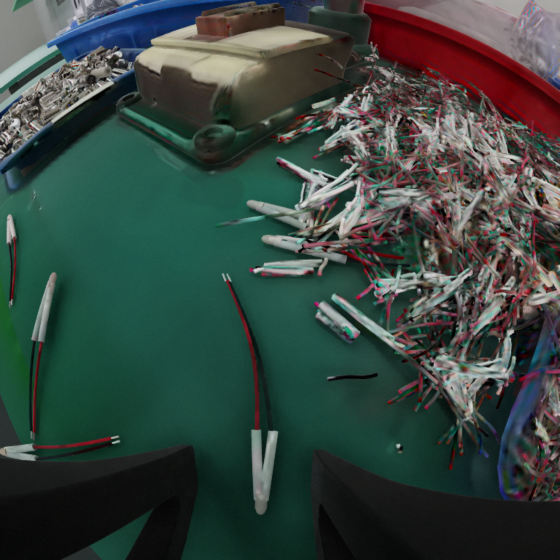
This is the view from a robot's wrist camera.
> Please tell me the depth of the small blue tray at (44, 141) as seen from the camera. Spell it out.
twelve centimetres
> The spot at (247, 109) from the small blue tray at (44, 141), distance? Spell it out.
fifteen centimetres
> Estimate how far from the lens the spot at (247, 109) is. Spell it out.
ten centimetres
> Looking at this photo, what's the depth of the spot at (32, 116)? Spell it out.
thirteen centimetres
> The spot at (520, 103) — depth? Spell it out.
thirteen centimetres
